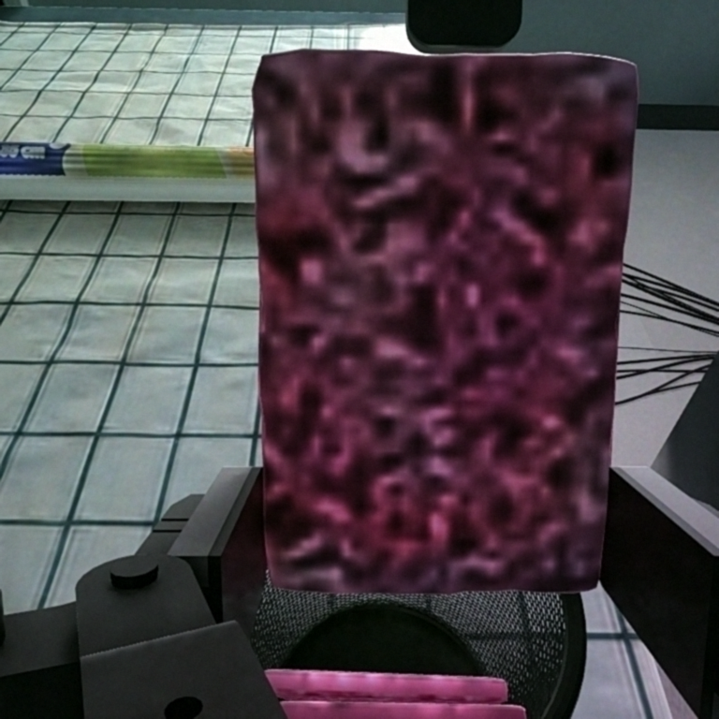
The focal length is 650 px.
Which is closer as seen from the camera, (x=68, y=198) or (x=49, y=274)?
(x=49, y=274)

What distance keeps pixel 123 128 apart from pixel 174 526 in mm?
514

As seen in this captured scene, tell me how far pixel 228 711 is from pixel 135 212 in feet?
1.473

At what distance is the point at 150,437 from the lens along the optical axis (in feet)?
1.031

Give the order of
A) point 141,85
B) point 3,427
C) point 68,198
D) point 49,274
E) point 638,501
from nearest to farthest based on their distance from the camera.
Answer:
point 638,501
point 3,427
point 49,274
point 68,198
point 141,85

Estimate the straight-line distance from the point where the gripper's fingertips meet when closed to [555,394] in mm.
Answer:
31

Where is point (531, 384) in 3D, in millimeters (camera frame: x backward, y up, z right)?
(-108, -4, 29)

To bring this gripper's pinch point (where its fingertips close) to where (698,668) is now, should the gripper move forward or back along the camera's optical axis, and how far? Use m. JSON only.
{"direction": "back", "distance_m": 0.033}

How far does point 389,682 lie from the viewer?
0.153 metres

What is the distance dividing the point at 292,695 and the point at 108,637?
0.354ft

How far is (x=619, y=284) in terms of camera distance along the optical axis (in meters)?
0.106

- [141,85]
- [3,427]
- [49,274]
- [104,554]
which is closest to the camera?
[104,554]

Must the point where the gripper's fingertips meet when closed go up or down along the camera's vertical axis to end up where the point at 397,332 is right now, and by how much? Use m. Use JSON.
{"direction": "up", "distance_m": 0.033}

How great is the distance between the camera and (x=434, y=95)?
0.331 ft

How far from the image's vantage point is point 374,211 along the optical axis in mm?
104

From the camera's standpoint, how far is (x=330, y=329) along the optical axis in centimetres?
10.7

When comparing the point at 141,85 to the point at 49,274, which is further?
the point at 141,85

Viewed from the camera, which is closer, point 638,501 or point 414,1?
point 638,501

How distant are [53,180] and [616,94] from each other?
1.378 ft

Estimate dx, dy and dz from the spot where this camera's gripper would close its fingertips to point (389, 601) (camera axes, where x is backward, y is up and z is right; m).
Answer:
(-0.138, -0.065, -0.001)

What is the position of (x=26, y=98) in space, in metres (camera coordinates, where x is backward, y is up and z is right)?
(-0.567, 0.227, -0.289)

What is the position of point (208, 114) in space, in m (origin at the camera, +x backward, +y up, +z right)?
(-0.553, 0.208, -0.128)

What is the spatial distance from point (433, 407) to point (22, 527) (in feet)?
0.788

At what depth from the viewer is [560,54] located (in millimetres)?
100

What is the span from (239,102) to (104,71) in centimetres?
14.5

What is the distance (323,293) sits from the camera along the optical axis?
0.347 feet

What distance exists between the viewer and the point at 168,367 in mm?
349
